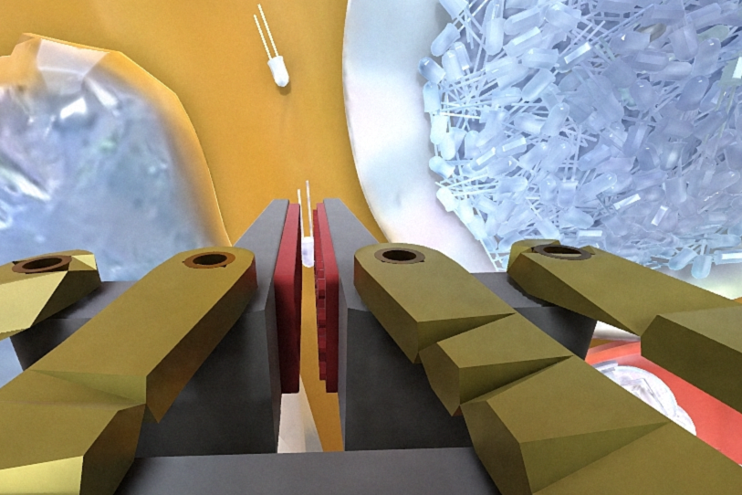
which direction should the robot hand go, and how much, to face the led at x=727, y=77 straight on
Right by 4.8 inches, then up by 1.7 inches

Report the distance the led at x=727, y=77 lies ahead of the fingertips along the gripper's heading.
0.7 inches

